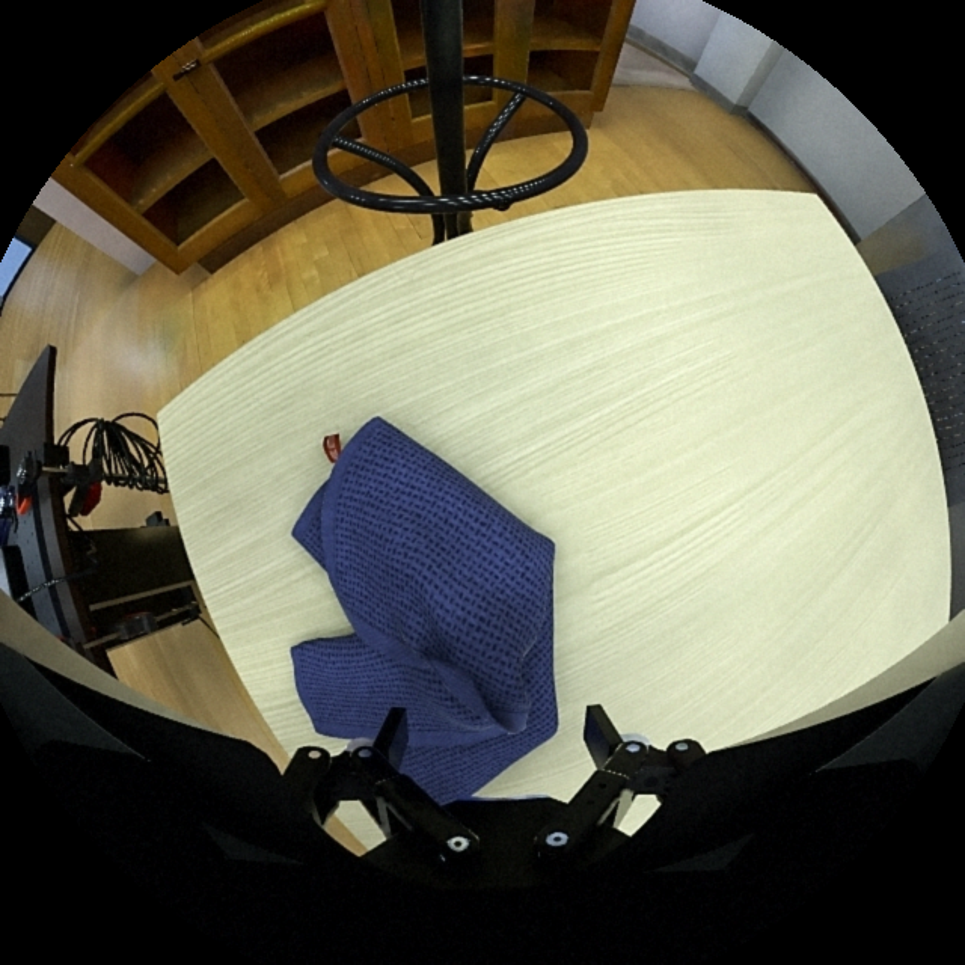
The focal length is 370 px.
- In the picture from the camera on the wrist, what's the up/down difference between the black coat rack at pixel [459, 201] and the gripper's direction line? Reply in plain English.
- Jog 38.2 cm up.
- Does the TCP fall short of the black coat rack at pixel [459, 201] after 3.4 cm along its heading?
- Yep.
- what's the in-plane offset to the spot at [726, 273] from the tool tip's line
Reply in plain English.
- Shift it 21.6 cm right and 31.3 cm up.
- tool tip to the spot at [805, 336], in tool frame
Reply in plain English.
- Should be 31.3 cm right, 26.6 cm up and 5.9 cm forward.
- Forward gap along the gripper's pointing direction between gripper tips and the spot at [837, 572]? Reply in plain English.
- 6.3 cm more.
